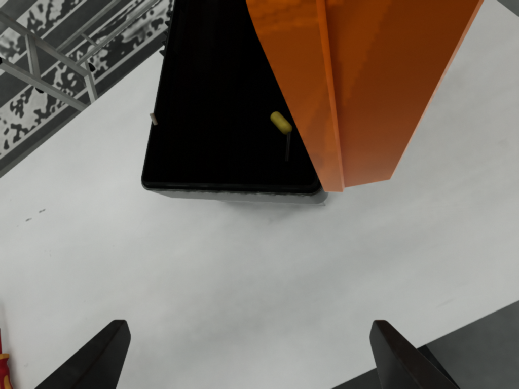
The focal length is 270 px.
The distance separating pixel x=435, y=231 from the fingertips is 29.0 cm.
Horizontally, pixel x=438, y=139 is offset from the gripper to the right.
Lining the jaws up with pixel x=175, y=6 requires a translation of 8.9 cm left and 14.2 cm up.
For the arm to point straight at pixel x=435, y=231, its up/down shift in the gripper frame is 8.5 cm down.
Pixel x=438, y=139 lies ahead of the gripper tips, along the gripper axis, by 25.5 cm.
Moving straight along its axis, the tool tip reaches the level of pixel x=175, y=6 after 29.0 cm.
